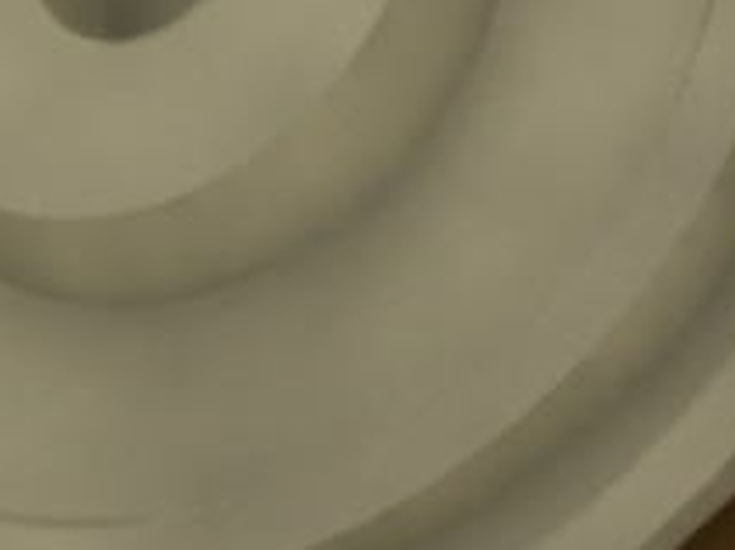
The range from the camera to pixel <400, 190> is 30.7 cm.
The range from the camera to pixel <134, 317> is 31.4 cm.
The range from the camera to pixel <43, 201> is 31.2 cm.
